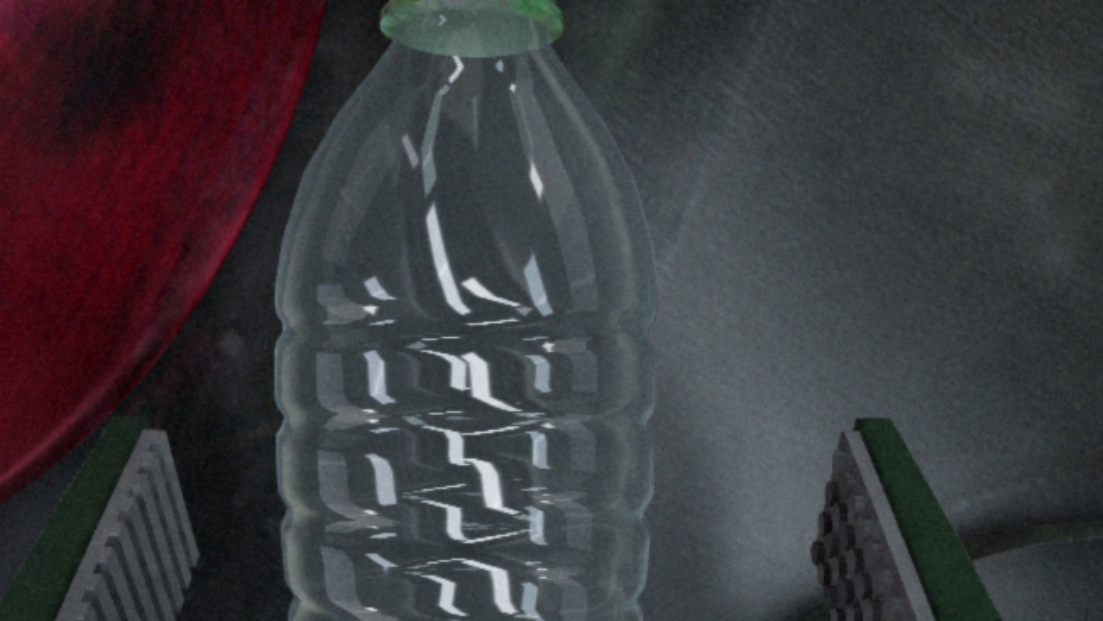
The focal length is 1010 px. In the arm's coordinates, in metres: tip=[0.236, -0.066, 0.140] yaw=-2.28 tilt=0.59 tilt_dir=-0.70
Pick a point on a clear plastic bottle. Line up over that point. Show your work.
Clear plastic bottle: pixel (510, 317)
Going straight down, the gripper lands at: (511, 417)
Gap right in the image ≈ 0.001 m
Gap up in the image ≈ 0.016 m
Image right, in the arm's axes = (cos(yaw), sin(yaw)) = (cos(-2.28), sin(-2.28)) = (-0.651, -0.759)
Image up, in the arm's axes = (-sin(yaw), cos(yaw)) = (0.759, -0.651)
Move = gap right × image right + gap up × image up = 0.001 × (-0.651, -0.759) + 0.016 × (0.759, -0.651) = (0.011, -0.011) m
Goal = tip + move = (0.236, -0.066) + (0.011, -0.011) = (0.247, -0.077) m
Distance to move = √(0.011² + (-0.011)²) = 0.016 m
Lined up before moving (within 0.02 m)? 0.016 < 0.02, so yes
